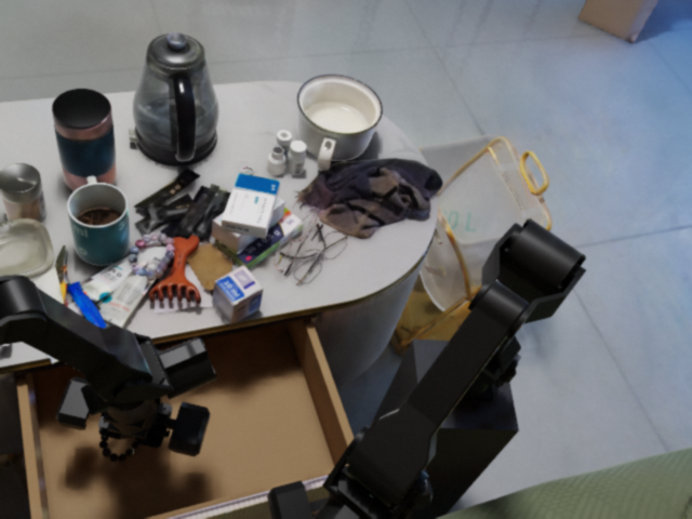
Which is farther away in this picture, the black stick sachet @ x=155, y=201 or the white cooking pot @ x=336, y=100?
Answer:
white cooking pot
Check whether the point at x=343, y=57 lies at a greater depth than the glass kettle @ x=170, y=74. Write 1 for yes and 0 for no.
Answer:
1
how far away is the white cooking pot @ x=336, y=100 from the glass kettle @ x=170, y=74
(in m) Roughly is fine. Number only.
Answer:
0.3
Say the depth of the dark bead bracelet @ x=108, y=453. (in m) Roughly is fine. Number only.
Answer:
1.0
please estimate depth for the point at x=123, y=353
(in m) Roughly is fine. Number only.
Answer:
0.8
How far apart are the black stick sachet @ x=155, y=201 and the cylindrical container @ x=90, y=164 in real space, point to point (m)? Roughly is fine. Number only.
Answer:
0.1
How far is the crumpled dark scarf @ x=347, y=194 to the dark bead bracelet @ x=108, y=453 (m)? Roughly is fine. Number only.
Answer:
0.5
